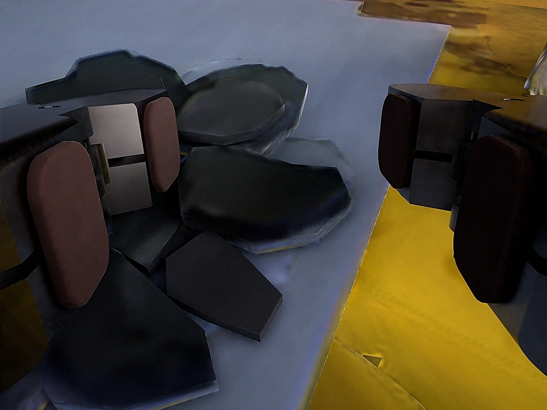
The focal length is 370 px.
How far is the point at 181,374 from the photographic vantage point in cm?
9.7

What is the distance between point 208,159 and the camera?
0.155 m

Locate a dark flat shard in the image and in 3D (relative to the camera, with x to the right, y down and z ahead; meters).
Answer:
[247, 189], at (-0.011, -0.006, 0.147)

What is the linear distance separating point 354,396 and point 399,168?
0.241 feet

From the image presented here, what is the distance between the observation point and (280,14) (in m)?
0.344

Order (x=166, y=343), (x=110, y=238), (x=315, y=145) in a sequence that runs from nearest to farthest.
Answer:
(x=166, y=343)
(x=110, y=238)
(x=315, y=145)

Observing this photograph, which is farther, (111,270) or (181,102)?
(181,102)

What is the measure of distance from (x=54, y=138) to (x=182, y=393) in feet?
0.226

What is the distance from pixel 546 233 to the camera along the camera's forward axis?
54 millimetres

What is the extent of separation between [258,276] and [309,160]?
77 mm

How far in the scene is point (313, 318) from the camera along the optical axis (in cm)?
12.0

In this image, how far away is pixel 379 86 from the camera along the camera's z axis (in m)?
0.234

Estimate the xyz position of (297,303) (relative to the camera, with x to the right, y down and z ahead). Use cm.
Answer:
(0.8, 3.3, 12.4)

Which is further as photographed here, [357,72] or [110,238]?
[357,72]

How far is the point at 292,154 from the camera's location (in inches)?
7.29

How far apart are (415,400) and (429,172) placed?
0.076m

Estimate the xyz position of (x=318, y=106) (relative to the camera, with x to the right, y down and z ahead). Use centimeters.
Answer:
(2.7, -5.9, 21.9)

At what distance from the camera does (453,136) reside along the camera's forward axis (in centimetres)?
10.5
